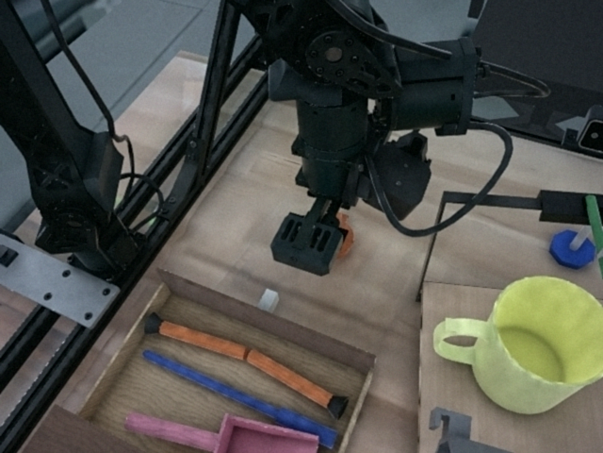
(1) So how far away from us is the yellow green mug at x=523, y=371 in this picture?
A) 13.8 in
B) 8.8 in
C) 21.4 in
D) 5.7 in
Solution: A
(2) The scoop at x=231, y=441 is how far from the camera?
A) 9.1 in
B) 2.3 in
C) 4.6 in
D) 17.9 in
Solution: D
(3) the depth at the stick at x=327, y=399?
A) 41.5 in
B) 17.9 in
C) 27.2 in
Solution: B
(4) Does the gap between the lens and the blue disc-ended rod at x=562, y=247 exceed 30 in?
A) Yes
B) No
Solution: B
